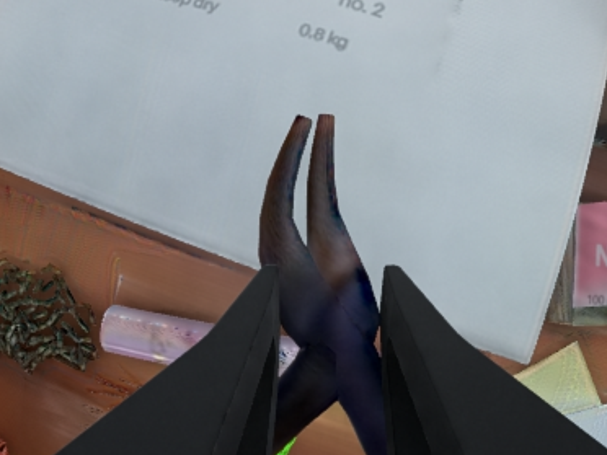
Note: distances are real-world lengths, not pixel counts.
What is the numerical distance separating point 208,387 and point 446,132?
0.612 ft

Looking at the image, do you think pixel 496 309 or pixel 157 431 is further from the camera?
pixel 496 309

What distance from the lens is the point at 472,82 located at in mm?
233

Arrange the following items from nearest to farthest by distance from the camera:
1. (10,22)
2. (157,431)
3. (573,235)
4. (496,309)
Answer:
(157,431), (496,309), (10,22), (573,235)

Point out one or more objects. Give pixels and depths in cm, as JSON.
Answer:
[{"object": "blue handled pliers", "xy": [332, 291], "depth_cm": 11.8}]

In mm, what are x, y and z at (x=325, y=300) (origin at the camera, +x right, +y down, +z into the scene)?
(4, 15, 117)

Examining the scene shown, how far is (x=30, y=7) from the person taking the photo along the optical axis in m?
0.244

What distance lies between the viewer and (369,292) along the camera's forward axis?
11.8cm

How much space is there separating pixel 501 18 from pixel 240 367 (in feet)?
0.721

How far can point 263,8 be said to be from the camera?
239 mm

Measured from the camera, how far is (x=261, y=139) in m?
0.233

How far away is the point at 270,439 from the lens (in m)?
0.103

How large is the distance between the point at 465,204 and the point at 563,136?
0.182 ft

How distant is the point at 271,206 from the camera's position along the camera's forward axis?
0.398 feet

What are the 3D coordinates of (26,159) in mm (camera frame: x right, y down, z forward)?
(-124, -30, 235)

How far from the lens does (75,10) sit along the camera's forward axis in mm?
242

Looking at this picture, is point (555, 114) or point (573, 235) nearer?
point (555, 114)

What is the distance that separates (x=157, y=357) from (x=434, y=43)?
221mm
